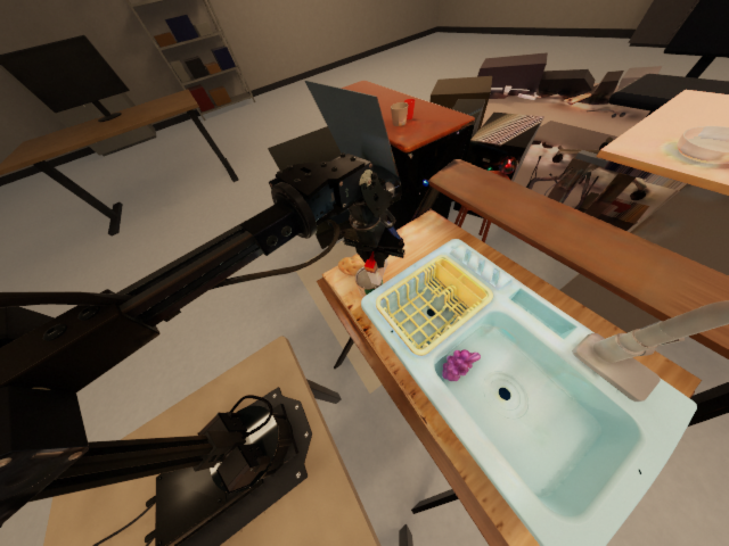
> Give me the depth of pixel (x=535, y=345). I need it in centimetres. Leave out the unit.
33.8
> In this picture, how far from the camera is the gray faucet at (x=625, y=346)? I need it in centimetres. Leave out the unit.
26.3
> Compare pixel (x=546, y=199) with the blue toy sink at (x=564, y=493): which one is closer to the camera?
blue toy sink at (x=564, y=493)
